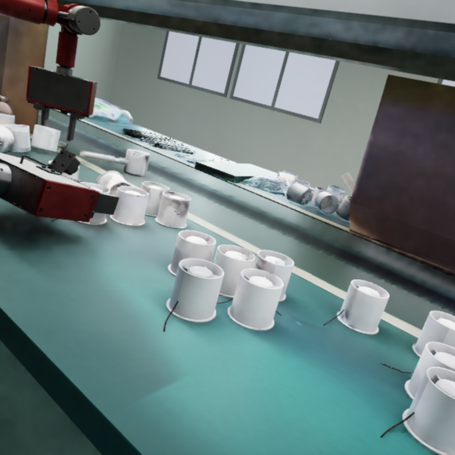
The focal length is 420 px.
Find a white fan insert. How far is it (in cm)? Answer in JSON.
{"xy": [186, 299], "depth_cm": 43.8}
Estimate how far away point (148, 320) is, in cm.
42.2
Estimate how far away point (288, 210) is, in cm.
113.7
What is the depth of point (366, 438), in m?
0.343
